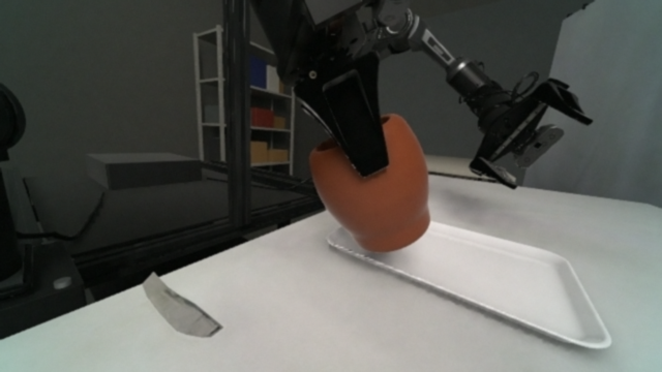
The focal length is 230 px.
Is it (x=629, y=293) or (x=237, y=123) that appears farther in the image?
(x=237, y=123)

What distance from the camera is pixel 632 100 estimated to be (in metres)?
0.90

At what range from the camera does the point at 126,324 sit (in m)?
0.17

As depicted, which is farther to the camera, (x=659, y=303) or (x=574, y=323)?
(x=659, y=303)

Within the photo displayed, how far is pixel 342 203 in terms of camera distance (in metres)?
0.19

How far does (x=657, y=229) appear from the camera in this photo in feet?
1.57

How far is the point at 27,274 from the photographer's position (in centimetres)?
17.7

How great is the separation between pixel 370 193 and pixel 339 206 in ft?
0.10

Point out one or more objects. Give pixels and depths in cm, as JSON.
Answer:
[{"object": "dark cable", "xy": [29, 236], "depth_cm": 26.3}, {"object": "white tray", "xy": [557, 308], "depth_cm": 21.0}]

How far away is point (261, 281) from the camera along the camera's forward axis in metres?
0.23

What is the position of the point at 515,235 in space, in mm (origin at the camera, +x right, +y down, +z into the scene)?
(317, 84, 395)

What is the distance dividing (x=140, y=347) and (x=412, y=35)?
2.031 feet

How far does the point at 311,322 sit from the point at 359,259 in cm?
11.2

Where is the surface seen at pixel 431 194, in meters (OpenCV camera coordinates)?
(0.291, 0.025, 0.664)

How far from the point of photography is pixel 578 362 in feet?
0.53

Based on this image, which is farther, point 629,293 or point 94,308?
point 629,293

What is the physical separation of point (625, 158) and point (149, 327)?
1.49m

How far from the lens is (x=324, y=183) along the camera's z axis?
19.0 centimetres
